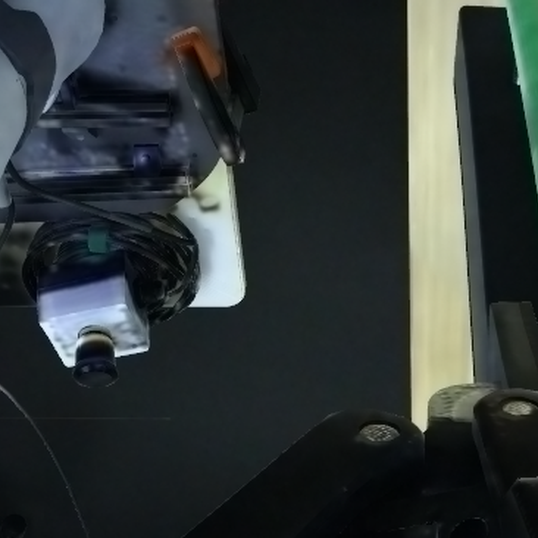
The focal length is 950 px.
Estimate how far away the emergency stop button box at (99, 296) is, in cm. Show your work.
Real span ≈ 10.6 cm
Endpoints: (90, 256), (117, 371)
Span in pixels = √((117 − 90)² + (371 − 256)²) = 118 px
Depth = focal length × real span ÷ span in pixels = 950 × 10.6 ÷ 118 = 85.3 cm
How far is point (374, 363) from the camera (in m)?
2.041
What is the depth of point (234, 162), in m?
0.759
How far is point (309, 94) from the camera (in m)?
1.611
